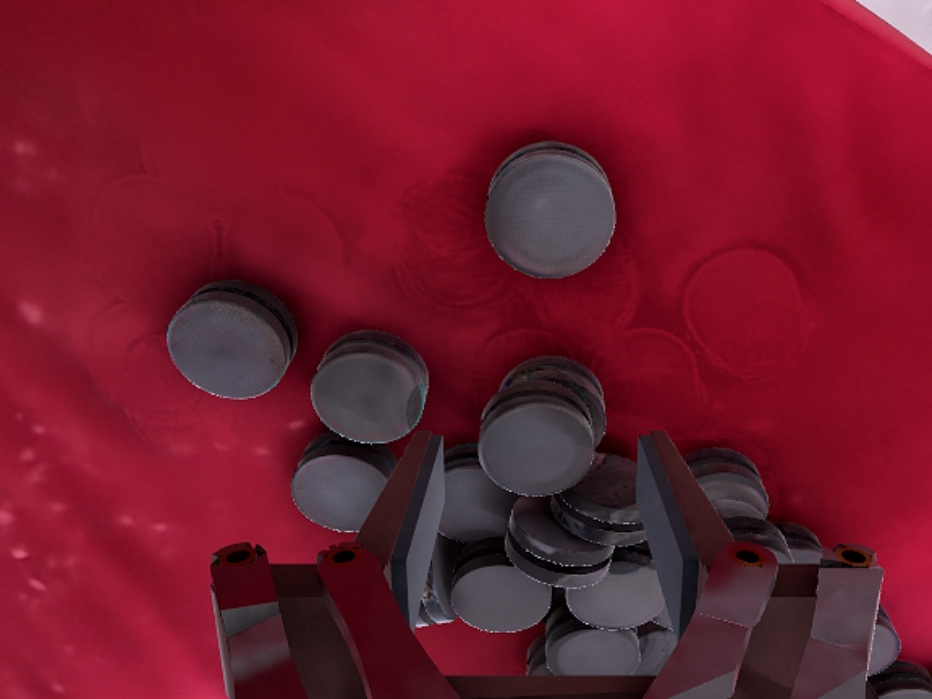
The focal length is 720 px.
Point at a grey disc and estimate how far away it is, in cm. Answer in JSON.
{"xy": [534, 455], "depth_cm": 20.6}
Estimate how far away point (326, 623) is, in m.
0.124
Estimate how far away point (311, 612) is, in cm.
12.3
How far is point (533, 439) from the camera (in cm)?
20.3
